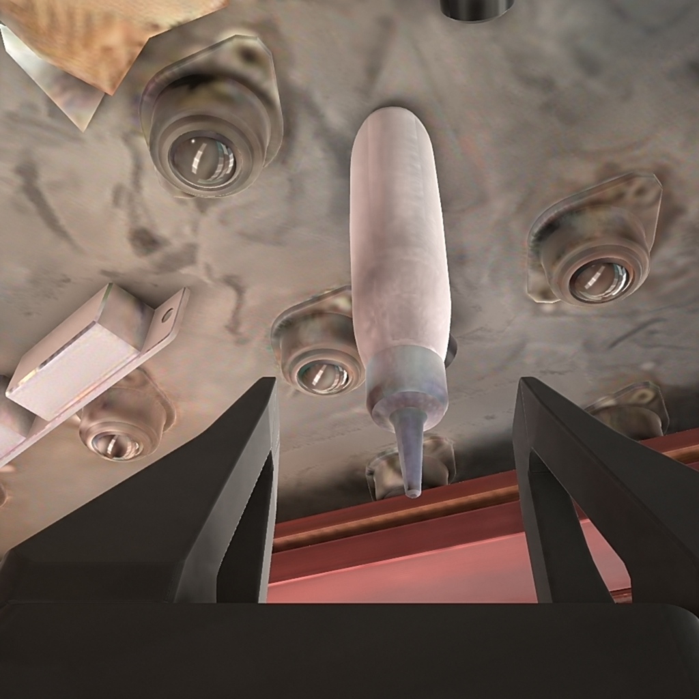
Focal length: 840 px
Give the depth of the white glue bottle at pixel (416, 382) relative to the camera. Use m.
0.150 m.

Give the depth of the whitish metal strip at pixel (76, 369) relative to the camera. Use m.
0.231 m.

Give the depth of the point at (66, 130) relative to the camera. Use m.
0.192 m.

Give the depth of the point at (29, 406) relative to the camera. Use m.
0.243 m.

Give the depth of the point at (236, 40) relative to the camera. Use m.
0.173 m.

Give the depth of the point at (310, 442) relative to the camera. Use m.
0.286 m.

